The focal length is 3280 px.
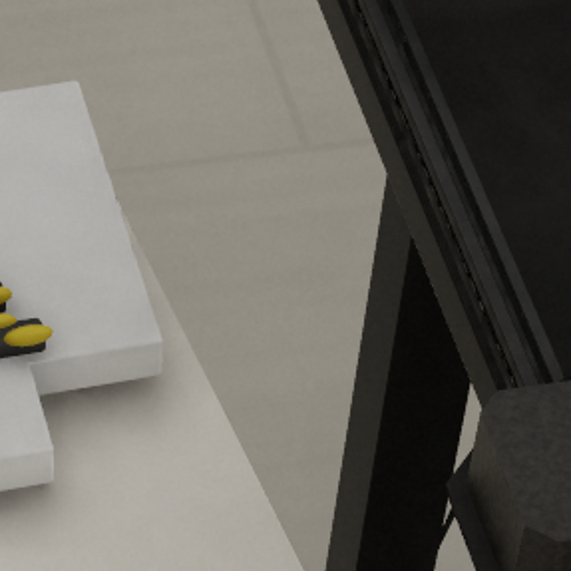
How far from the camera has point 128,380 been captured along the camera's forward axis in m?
1.471

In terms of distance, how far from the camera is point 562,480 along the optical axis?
1.324 meters

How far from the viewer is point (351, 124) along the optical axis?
2.653 m

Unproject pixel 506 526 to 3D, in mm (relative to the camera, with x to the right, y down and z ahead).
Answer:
(89, 97, 1330)

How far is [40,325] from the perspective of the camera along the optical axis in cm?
142.5

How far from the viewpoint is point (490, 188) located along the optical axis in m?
1.552

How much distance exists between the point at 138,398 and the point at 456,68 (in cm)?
26.0

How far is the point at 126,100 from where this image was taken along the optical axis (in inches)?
104.32

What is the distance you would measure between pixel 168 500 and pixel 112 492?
25 mm

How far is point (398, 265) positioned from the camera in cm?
175.9

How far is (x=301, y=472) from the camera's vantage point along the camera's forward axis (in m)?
2.391

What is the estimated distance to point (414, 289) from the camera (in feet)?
5.768

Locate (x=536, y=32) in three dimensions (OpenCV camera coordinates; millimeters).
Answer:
(124, -125, 1632)

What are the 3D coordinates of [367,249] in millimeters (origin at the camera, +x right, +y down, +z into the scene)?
(63, -28, 2556)
